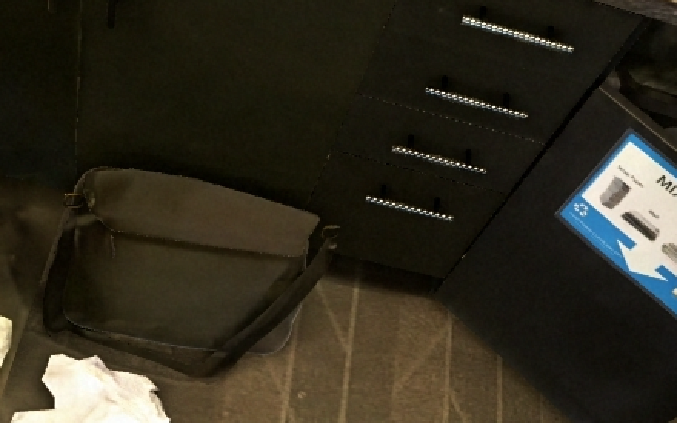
closer to viewer the mixed paper cabinet door seen at (602, 333) vs the drawer seen at (446, 94):
The drawer
distance camera to the dark bag seen at (139, 243):
150 centimeters
camera depth of the spot at (673, 202):
128 centimeters
the spot at (74, 22) depth (from camera):
126 centimeters
the spot at (316, 231) distance from viewpoint:
164 centimeters
additional distance the spot at (356, 377) beyond the spot at (676, 156):
44 centimeters
closer one (the spot at (453, 408), the spot at (373, 114)):
The spot at (373, 114)
